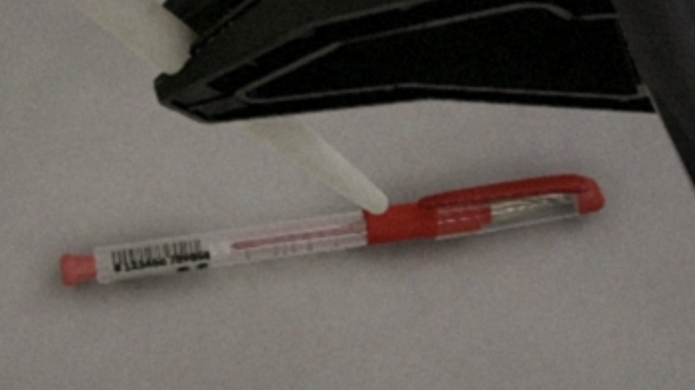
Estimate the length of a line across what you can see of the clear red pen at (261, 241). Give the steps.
True span ≈ 10.1 cm
Opposite edges: (61, 269), (436, 217)
Span in pixels = √((436 - 61)² + (269 - 217)²) = 379 px
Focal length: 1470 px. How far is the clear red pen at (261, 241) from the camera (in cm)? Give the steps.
Distance from the camera = focal length × true span / span in pixels = 1470 × 10.1 / 379 = 39.2 cm
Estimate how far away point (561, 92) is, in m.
0.207
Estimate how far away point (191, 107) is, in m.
0.218
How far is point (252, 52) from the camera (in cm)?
19.8
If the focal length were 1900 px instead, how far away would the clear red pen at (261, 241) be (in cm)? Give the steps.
Distance from the camera = focal length × true span / span in pixels = 1900 × 10.1 / 379 = 50.6 cm
